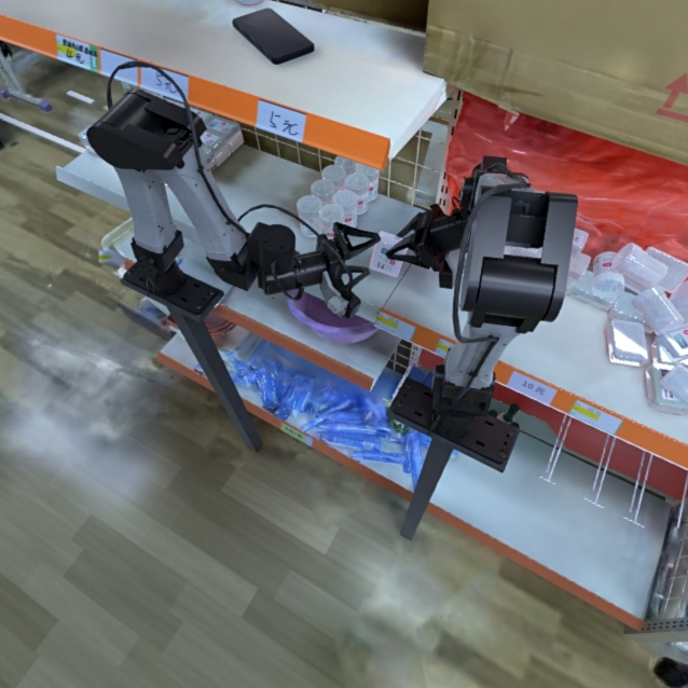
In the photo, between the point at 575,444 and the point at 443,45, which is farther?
the point at 575,444

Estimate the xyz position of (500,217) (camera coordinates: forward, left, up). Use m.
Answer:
(0.462, -0.150, 0.121)

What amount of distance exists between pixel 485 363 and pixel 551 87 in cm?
38.0

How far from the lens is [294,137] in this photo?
67.5 cm

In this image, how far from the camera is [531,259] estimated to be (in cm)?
47.2

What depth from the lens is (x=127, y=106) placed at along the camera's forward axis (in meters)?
0.638

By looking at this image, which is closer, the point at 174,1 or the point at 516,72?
the point at 516,72

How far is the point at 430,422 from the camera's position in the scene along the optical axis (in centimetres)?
80.5

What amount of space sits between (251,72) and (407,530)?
4.247ft

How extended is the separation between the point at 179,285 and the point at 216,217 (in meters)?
0.289

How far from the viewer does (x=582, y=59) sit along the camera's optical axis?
1.952ft

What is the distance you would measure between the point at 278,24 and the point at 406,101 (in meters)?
0.288

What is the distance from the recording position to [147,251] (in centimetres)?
84.7

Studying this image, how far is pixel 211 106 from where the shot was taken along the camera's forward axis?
71.6 centimetres

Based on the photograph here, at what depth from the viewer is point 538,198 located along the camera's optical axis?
480 millimetres

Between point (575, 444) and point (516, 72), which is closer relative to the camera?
point (516, 72)

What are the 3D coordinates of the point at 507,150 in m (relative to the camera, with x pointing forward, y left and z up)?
(0.814, -0.276, 0.327)
